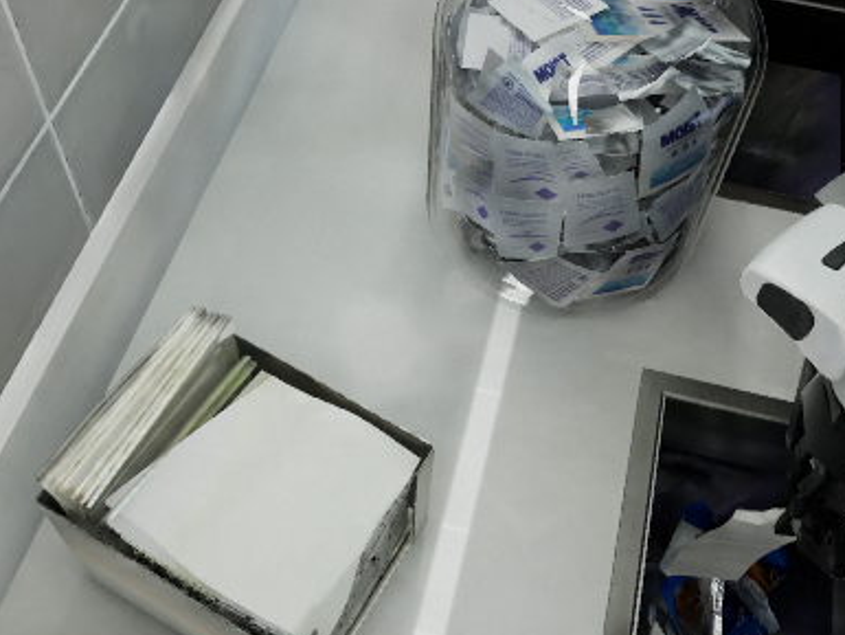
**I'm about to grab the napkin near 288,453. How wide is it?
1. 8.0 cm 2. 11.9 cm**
2

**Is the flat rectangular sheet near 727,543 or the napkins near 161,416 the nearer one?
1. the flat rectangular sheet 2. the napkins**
2

